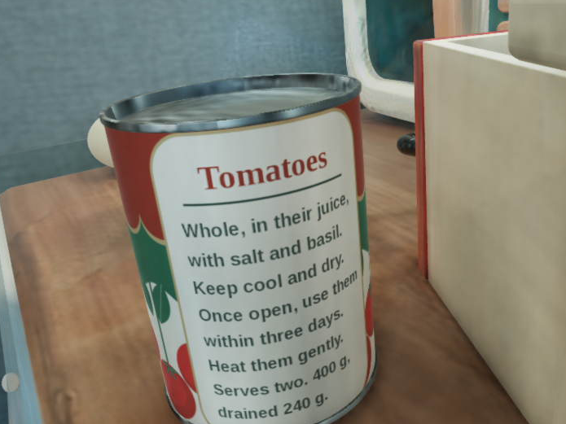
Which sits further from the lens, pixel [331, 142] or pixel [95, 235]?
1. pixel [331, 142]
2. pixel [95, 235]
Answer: 2
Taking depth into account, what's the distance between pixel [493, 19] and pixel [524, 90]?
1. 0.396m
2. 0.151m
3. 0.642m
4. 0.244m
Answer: 4
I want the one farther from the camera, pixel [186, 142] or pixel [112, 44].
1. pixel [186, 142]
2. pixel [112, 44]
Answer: 2
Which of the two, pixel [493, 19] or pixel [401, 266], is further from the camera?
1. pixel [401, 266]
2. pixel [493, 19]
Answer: 2
